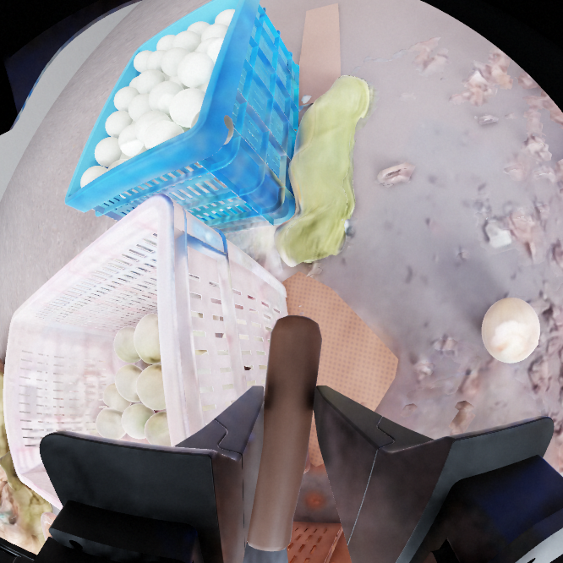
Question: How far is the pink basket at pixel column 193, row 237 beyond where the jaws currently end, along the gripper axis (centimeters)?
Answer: Roughly 20.5 centimeters.

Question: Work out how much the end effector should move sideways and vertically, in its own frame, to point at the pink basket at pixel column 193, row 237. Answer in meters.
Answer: Move the gripper 0.077 meters to the left and 0.062 meters up.

